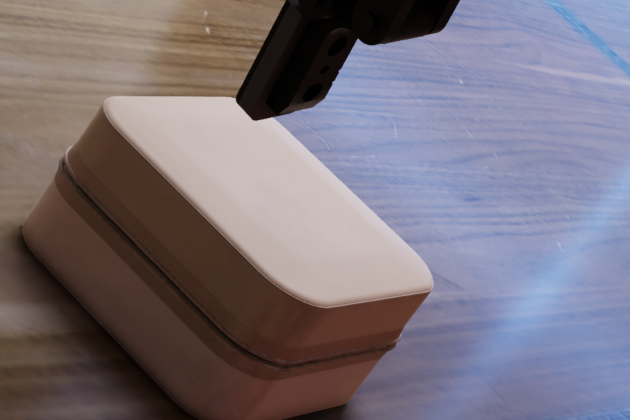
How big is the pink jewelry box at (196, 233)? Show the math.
Physical size ≈ 12.2 cm
Edges: (86, 128), (358, 387)
Apparent size = √((358 - 86)² + (387 - 128)²) = 376 px
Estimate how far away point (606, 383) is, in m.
0.866
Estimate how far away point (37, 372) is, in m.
0.617
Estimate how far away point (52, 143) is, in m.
0.748
